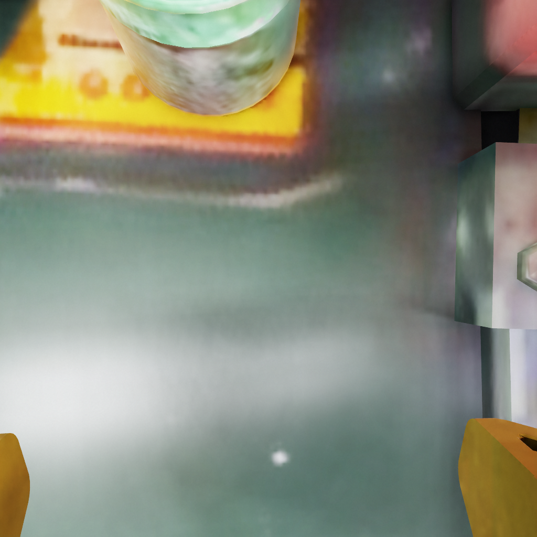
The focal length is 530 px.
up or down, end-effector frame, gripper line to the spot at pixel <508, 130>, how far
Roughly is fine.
2cm up
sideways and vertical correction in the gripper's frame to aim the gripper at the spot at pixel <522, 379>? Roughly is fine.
8cm right, then 3cm down
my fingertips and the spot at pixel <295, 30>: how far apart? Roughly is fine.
About 12cm
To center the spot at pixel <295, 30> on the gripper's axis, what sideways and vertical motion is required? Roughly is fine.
2cm right, then 6cm up
